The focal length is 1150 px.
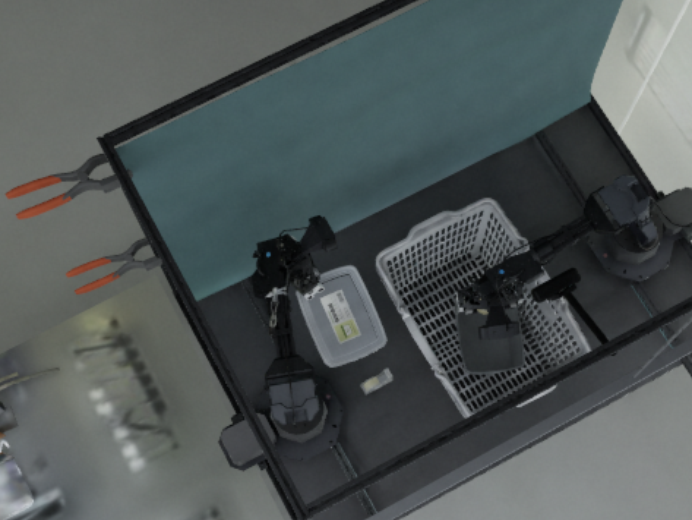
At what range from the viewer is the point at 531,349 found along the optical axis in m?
2.834

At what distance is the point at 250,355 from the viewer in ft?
9.320

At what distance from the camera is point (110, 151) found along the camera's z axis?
205.1 cm

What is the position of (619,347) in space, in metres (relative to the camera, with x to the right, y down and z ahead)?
(0.457, 0.147, 1.922)

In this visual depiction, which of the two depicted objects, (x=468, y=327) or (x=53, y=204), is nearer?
(x=53, y=204)

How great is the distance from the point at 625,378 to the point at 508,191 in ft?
4.348

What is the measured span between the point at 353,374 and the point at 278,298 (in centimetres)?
52.0

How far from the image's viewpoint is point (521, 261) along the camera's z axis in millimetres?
2514

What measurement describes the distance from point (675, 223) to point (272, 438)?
1.123 m

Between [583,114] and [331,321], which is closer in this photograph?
[331,321]

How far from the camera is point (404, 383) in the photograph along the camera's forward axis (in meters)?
2.816

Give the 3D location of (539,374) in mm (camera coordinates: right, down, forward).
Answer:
(472, 279, 2813)

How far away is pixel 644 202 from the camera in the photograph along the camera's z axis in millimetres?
2470

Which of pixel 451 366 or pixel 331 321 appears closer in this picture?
pixel 331 321

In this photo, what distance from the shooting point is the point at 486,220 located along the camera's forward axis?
2.763 meters

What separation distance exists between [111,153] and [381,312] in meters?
1.018

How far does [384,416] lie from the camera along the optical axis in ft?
9.149
